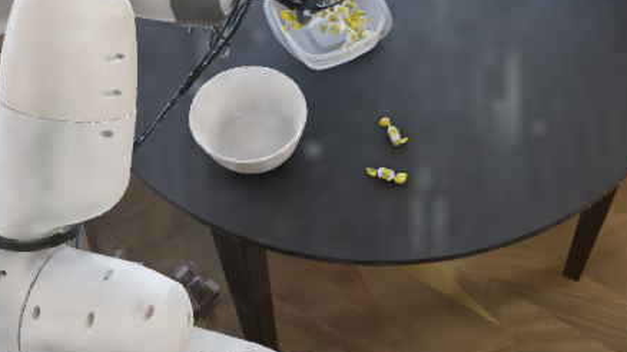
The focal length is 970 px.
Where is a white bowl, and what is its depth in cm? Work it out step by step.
Location: (252, 138)
Opposite edges: (211, 78), (288, 156)
Apparent span = sqrt((288 - 211)^2 + (156 - 78)^2) = 110 px
True span: about 16.1 cm
Distance = focal length * true span / apparent span = 970 * 16.1 / 110 = 142.0 cm
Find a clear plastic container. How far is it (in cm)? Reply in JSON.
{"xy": [309, 42], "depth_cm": 151.3}
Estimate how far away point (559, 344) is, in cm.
207.7
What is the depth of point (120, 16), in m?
0.78
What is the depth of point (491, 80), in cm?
150.1
